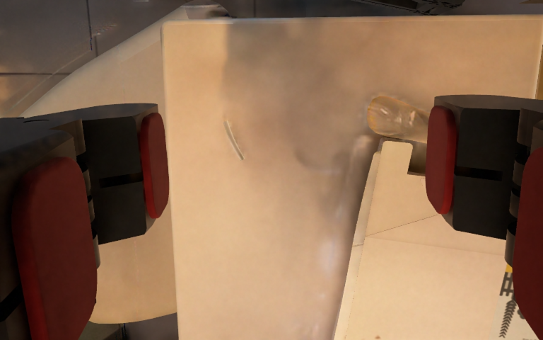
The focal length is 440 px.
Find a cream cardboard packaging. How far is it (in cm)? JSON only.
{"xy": [360, 223], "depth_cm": 32.0}
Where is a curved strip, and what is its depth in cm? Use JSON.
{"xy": [232, 139], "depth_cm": 34.3}
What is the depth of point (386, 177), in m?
0.307
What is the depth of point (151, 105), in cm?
16.3
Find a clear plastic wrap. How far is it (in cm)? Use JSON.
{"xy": [392, 124], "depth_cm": 30.6}
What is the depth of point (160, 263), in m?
0.688
